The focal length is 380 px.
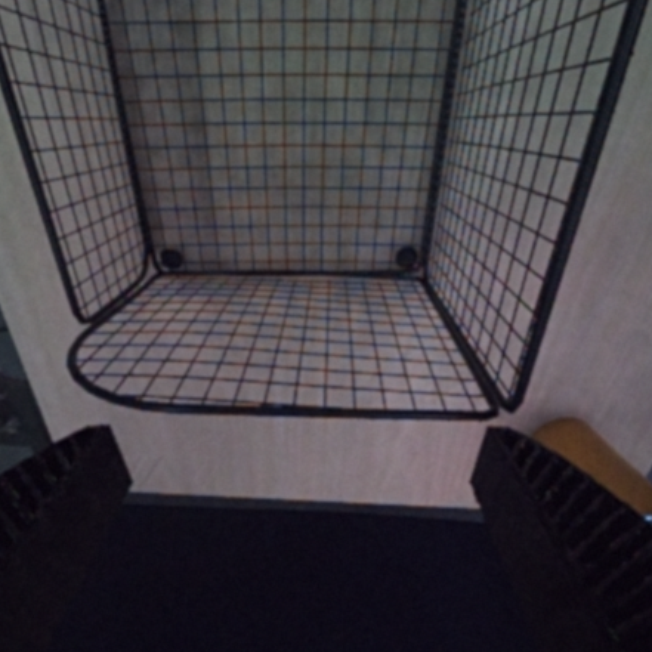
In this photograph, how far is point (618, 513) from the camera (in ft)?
0.280

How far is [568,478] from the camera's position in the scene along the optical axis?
95 millimetres

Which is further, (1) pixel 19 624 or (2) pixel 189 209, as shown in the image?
(2) pixel 189 209

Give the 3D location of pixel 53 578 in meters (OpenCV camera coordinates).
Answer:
(-0.062, 0.057, 0.087)

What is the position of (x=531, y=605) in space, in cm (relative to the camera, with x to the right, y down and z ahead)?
(4.6, 6.3, 8.8)

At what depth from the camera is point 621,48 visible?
9.3cm

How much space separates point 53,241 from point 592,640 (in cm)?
22.7

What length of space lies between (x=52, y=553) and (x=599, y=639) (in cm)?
11.0

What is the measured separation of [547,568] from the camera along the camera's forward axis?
0.268 ft

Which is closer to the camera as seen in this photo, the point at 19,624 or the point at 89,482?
the point at 19,624

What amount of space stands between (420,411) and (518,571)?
6.4 cm

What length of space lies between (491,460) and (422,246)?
0.196 meters

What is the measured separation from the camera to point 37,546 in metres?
0.082

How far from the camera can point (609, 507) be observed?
0.090 m

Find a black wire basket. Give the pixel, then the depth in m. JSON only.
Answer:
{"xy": [586, 178], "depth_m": 0.107}

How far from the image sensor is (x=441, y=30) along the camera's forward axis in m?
0.216

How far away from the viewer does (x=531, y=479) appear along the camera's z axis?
0.353 ft

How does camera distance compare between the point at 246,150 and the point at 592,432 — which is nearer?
the point at 246,150
